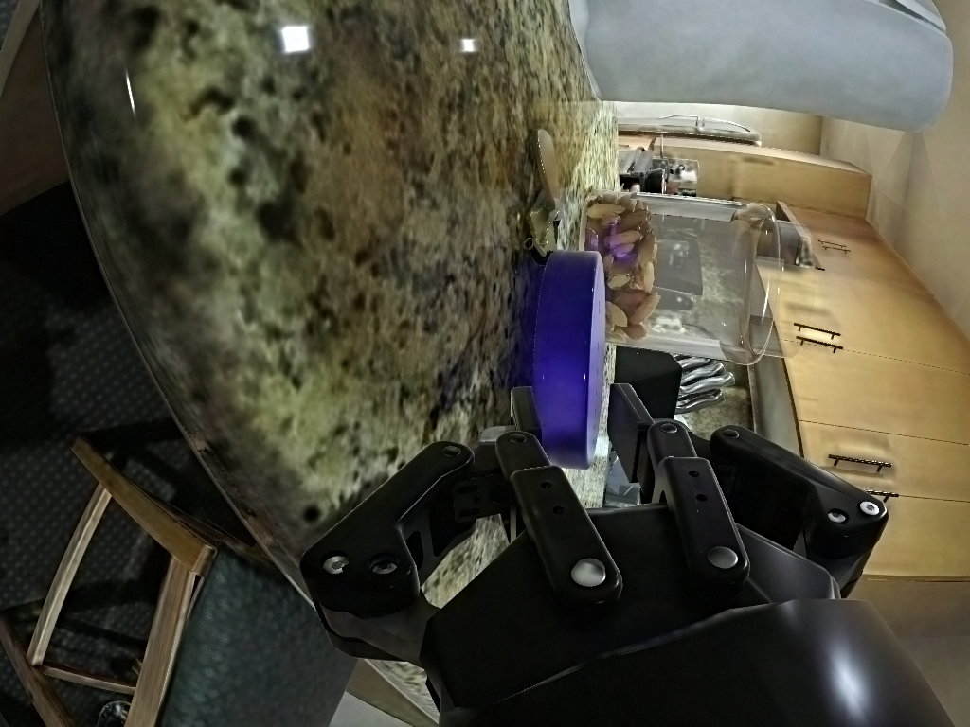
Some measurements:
What 3D move, in the hand's own frame, puts the fingertips on the clear jar @ (698, 258) in mm? Use signs: + is right and down and forward.
(+104, -50, +119)
What's the sideways correction so the jaws line up with the spot at pixel (508, 139) in mm? Positive means right.
-24
The spot at pixel (781, 5) is the target. How far do I shift sideways and vertically to align in mm? Use signs: + is right and down.
(+150, -226)
The gripper tips — how far from the spot at pixel (559, 203) in mm?
103
wrist camera: gripper needs up or down to point at the spot at pixel (508, 139)?
up
